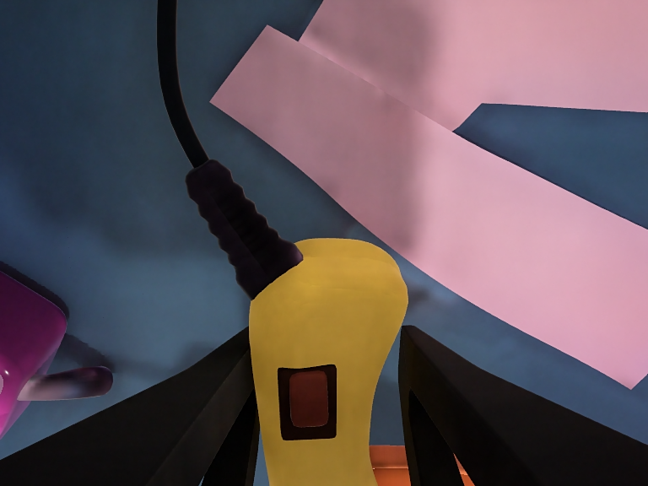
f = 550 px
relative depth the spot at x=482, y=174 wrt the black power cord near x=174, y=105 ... 0.055 meters
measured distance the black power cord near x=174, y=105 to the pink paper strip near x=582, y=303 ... 0.126 meters
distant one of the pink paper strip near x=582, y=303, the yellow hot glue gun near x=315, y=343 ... the pink paper strip
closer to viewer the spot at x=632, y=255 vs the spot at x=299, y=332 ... the spot at x=299, y=332
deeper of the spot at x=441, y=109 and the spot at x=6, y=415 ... the spot at x=6, y=415
